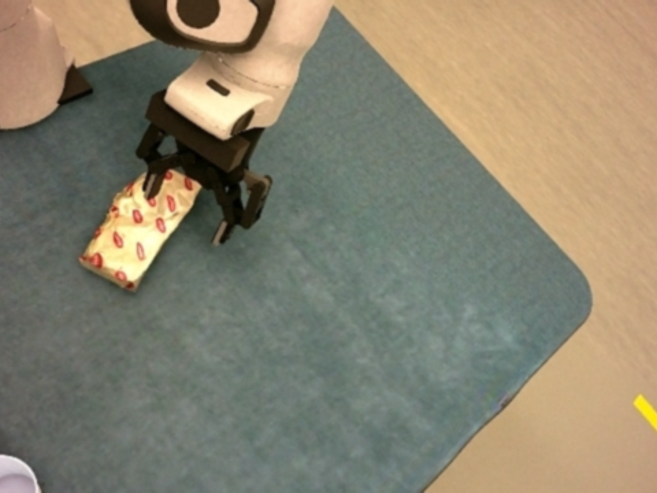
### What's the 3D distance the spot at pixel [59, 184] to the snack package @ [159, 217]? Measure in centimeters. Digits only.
13.2

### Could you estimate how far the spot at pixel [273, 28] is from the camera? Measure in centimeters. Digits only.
48.2

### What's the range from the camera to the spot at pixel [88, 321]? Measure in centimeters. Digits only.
64.6

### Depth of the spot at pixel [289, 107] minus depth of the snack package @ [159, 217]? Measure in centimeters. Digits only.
15.4

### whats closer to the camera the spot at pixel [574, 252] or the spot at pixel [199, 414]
spot at pixel [199, 414]

